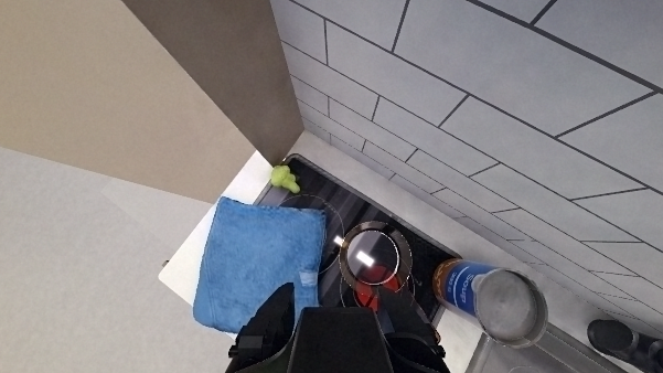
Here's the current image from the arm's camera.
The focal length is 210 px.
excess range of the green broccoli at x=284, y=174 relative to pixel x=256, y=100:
9 cm
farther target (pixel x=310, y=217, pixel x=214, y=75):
Pixel x=310, y=217
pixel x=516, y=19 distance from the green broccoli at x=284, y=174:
24 cm
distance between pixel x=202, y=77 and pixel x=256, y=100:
6 cm
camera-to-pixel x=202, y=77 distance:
13 cm
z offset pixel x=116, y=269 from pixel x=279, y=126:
68 cm
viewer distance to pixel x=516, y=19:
8 cm
